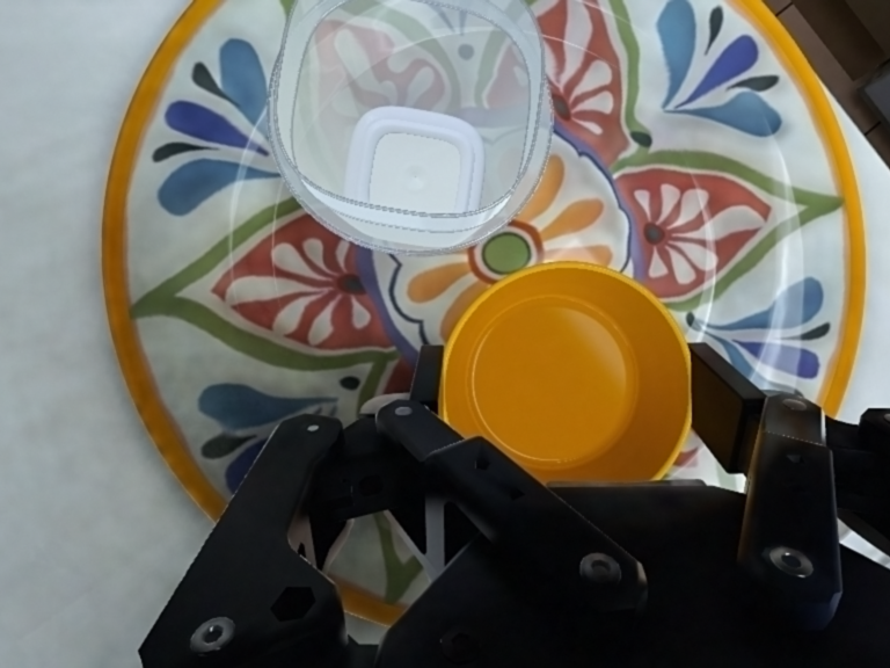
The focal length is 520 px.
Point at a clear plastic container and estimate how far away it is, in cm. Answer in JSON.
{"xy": [487, 144], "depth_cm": 18.3}
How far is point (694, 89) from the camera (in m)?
0.19
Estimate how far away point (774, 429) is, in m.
0.11
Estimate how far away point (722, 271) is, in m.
0.20
